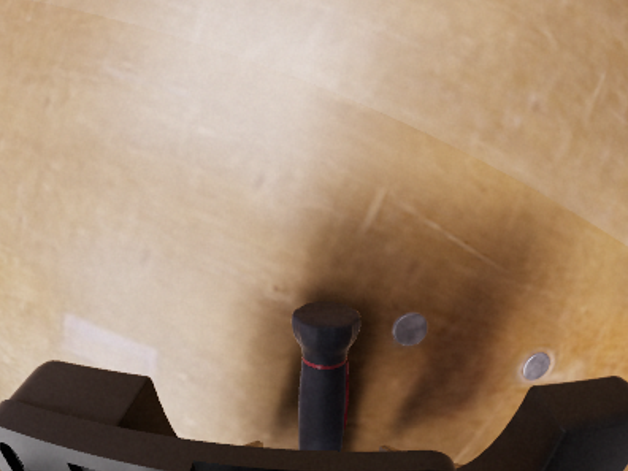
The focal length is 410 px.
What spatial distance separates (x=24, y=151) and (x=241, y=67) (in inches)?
3.77

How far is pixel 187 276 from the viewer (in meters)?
0.144

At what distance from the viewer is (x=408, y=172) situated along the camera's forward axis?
136 mm

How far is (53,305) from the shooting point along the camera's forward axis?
5.82 inches

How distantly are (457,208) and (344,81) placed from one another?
58 mm

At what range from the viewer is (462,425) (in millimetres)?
157

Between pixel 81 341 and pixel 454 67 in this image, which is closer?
pixel 454 67

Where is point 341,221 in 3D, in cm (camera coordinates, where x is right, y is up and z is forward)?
(0.9, 0.5, 13.9)

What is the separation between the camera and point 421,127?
132 mm

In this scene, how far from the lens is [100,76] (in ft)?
0.424

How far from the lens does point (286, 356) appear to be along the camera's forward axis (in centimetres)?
15.0

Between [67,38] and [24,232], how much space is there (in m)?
0.081

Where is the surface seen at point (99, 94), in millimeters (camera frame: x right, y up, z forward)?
(-79, 52, 130)

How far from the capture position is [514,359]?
0.150 m

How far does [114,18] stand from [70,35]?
0.020m

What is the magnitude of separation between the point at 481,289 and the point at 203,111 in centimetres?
11.9

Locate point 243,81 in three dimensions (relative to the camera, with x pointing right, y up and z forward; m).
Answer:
(-0.024, 0.052, 0.130)

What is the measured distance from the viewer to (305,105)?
0.131 m

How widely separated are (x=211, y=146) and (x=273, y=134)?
0.071ft

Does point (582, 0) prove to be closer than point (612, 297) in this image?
Yes
